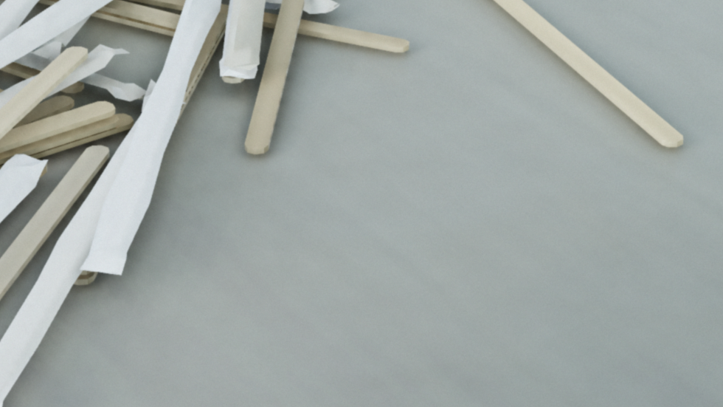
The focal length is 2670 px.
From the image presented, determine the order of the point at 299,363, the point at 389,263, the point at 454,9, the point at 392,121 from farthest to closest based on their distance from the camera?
the point at 454,9, the point at 392,121, the point at 389,263, the point at 299,363

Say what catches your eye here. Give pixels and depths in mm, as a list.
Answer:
- wrapped stir stick [248, 50]: 663 mm
- loose wrapped stick [108, 256]: 571 mm
- stray tan stick [647, 123]: 649 mm
- wooden stir stick [116, 9]: 700 mm

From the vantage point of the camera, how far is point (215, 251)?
0.594m

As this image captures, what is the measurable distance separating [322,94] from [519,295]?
10.9cm

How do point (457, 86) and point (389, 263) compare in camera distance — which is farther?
point (457, 86)

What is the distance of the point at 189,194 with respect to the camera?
0.618 meters

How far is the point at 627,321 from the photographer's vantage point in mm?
569

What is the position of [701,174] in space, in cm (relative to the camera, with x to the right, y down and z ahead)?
(8.0, -0.7, 63.0)

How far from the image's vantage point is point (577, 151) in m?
0.640

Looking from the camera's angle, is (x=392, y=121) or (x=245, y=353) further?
(x=392, y=121)

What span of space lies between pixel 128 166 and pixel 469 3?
5.62 inches

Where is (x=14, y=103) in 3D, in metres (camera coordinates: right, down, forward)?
(-0.082, -0.024, 0.629)

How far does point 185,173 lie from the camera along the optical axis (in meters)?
0.628

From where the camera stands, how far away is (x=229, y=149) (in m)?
0.639

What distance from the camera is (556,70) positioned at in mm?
681

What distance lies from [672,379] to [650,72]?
0.490 ft

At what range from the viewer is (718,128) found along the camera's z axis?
652mm

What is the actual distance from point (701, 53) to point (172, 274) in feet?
0.578
